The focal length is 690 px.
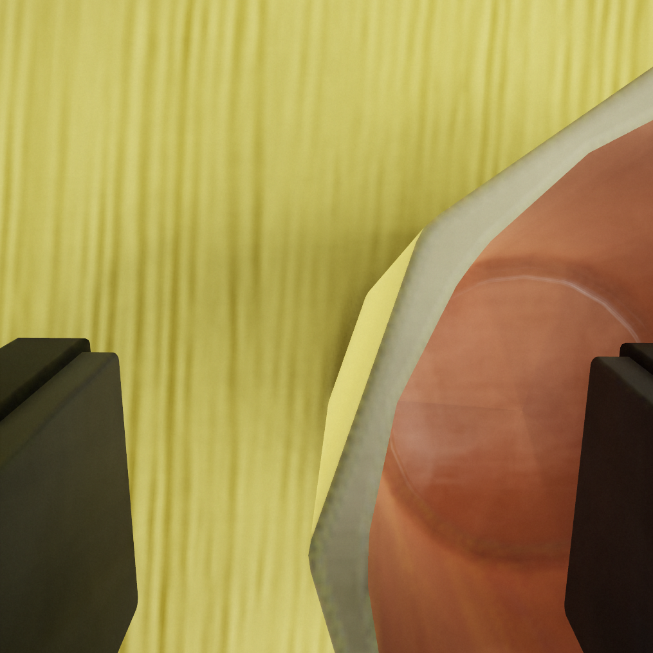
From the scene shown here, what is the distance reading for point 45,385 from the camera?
53mm

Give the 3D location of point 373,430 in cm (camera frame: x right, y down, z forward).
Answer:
(0.3, 0.7, 4.9)

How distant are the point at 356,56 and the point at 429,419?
80 mm

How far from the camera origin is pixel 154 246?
0.496ft

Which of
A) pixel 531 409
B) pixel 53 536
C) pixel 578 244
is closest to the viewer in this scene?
pixel 53 536

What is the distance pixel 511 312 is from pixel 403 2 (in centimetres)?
7.1

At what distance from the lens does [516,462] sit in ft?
0.478

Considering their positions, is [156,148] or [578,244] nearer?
[578,244]

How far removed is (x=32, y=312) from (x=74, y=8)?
0.220 ft

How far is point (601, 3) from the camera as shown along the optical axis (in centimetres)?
15.0

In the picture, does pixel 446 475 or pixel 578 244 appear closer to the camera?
pixel 578 244

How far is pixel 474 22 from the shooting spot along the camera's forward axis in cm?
15.0

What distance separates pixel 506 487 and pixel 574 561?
82 millimetres

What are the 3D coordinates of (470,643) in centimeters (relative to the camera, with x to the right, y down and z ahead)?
(2.1, 4.6, 10.0)

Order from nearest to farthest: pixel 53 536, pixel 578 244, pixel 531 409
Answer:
pixel 53 536 < pixel 578 244 < pixel 531 409

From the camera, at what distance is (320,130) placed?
15.1 centimetres

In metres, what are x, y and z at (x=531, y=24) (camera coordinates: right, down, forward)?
(0.044, -0.065, 0.150)

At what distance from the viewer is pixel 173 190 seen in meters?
0.151

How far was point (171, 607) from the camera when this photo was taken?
151mm

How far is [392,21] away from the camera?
0.150 metres

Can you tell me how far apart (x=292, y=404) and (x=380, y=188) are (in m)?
0.051

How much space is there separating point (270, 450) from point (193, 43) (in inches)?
3.55

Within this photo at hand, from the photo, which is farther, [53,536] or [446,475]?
[446,475]
